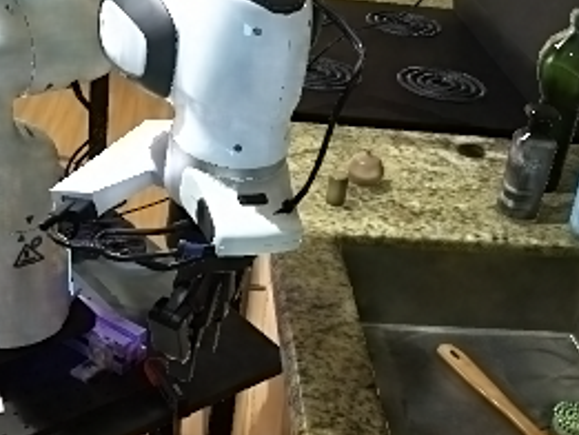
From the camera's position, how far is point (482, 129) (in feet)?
5.463

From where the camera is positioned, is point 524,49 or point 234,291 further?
point 524,49

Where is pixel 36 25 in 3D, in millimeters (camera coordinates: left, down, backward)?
(250, -190, -922)

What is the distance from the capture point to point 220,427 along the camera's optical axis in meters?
1.953

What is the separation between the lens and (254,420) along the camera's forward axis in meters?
1.570

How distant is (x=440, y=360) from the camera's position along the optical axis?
132.1cm

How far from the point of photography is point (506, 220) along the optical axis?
1381 millimetres

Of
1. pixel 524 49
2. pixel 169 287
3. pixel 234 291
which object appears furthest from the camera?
pixel 524 49

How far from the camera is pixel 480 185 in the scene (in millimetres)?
1476

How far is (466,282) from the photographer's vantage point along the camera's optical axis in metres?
1.348

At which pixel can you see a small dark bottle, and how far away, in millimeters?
(515, 205), 1371 millimeters

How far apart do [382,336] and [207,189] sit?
0.758 m

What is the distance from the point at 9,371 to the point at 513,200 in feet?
2.412

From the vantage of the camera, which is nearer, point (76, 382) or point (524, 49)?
point (76, 382)

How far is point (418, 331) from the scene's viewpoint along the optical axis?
1.374m

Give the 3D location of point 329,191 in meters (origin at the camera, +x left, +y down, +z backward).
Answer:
(-0.058, -0.037, -1.343)

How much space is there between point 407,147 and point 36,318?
0.735m

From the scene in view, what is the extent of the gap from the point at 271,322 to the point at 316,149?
0.294 metres
